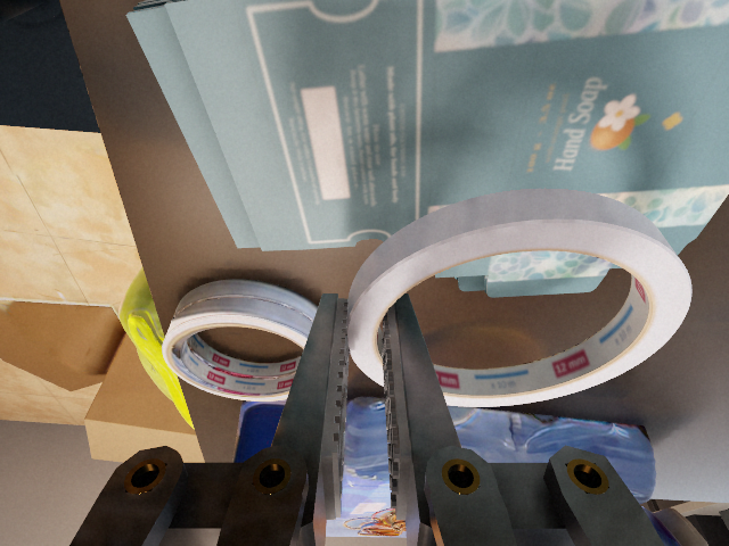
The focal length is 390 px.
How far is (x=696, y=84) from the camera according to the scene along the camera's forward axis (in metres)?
0.102

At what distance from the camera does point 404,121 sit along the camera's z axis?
11.0 centimetres

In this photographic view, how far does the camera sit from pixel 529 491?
64 mm

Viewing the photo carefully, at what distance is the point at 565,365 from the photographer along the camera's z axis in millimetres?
138

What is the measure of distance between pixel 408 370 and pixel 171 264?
0.155 m

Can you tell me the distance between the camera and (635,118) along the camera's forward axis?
0.109m

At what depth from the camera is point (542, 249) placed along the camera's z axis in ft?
0.287

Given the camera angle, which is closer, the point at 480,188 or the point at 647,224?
the point at 647,224

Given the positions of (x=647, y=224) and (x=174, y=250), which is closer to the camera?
(x=647, y=224)

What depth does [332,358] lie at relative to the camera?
0.094 meters

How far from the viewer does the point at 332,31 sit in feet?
0.306

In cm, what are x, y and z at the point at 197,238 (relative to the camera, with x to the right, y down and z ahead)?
(-7.9, -1.6, 18.4)

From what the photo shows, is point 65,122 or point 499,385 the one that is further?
point 65,122

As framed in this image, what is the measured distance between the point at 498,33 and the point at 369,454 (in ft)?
0.857

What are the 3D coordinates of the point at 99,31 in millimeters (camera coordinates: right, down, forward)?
(-82, -75, 120)

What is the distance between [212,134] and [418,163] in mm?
63

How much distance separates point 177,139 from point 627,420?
405 millimetres

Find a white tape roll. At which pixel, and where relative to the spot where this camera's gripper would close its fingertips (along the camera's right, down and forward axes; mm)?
(549,375), offset (67, 19, 19)
